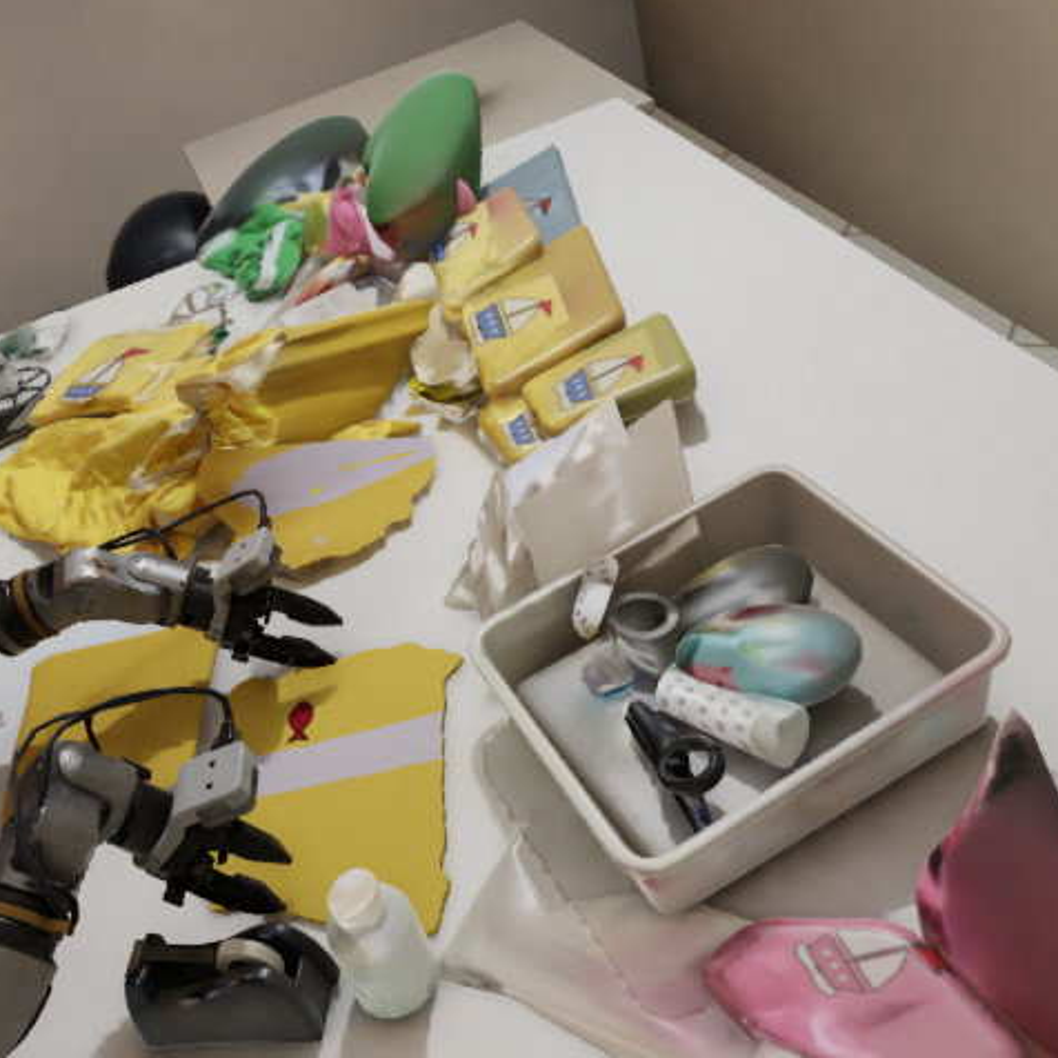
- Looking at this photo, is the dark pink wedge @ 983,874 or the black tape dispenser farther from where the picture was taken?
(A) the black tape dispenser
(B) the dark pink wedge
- (A) the black tape dispenser
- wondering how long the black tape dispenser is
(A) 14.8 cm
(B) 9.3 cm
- (A) 14.8 cm
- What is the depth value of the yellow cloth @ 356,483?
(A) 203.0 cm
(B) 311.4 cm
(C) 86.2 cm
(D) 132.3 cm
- (D) 132.3 cm
